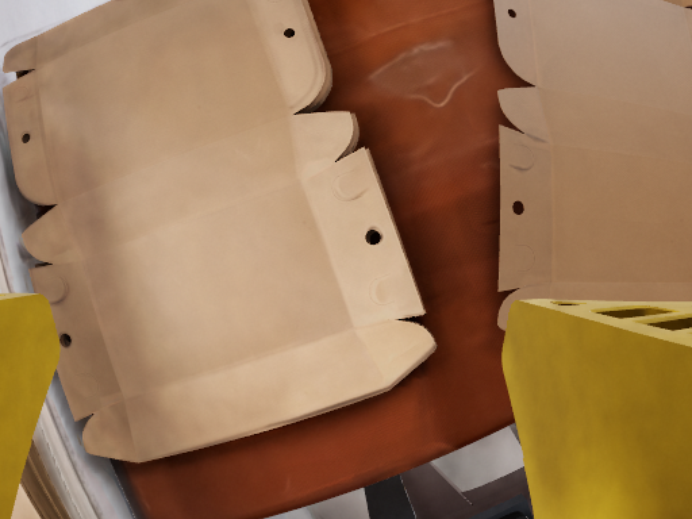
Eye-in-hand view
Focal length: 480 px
[INFO] the brown flat cardboard box sheet at pixel <604, 212> camera depth (m): 0.349
[INFO] larger camera distance the spot at <38, 12> or the spot at <388, 161>: spot at <38, 12>
[INFO] distance from camera to the spot at <448, 223> (m): 0.345
[INFO] the spot at <425, 285> distance from viewpoint (m): 0.343
[INFO] camera range to the spot at <645, 26> (m): 0.359
[INFO] the spot at <473, 31> distance from viewpoint (m): 0.352
[INFO] the spot at <562, 165> distance to camera (m): 0.348
